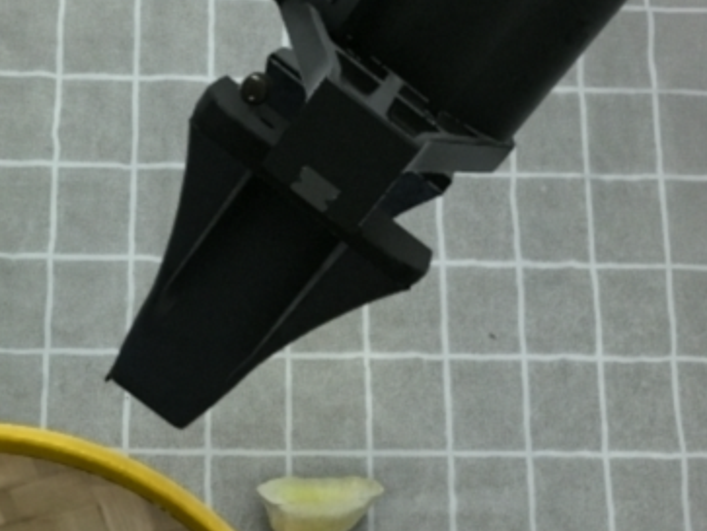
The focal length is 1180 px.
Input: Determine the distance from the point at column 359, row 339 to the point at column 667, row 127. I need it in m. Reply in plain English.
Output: The segment joining the point at column 359, row 339 and the point at column 667, row 127 has a length of 0.199 m.
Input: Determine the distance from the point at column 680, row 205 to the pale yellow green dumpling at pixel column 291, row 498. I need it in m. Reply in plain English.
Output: The segment joining the point at column 680, row 205 and the pale yellow green dumpling at pixel column 291, row 498 has a length of 0.255 m.
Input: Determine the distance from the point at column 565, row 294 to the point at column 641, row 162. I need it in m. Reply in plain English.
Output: The segment joining the point at column 565, row 294 and the point at column 641, row 162 has a length of 0.084 m.
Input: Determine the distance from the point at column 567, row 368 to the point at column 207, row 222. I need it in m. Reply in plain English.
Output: The segment joining the point at column 567, row 368 and the point at column 207, row 222 has a length of 0.382 m.
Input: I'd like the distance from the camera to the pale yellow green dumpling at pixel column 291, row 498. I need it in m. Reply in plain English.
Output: The range from the camera to the pale yellow green dumpling at pixel column 291, row 498 is 0.526 m.
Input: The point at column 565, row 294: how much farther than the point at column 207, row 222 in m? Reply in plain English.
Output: The depth offset of the point at column 565, row 294 relative to the point at column 207, row 222 is 0.363 m.
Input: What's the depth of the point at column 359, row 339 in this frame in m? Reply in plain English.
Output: From the lens, the point at column 359, row 339 is about 0.576 m away.
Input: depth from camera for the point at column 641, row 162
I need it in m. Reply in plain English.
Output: The distance between the lens and the point at column 641, row 162 is 0.623 m.
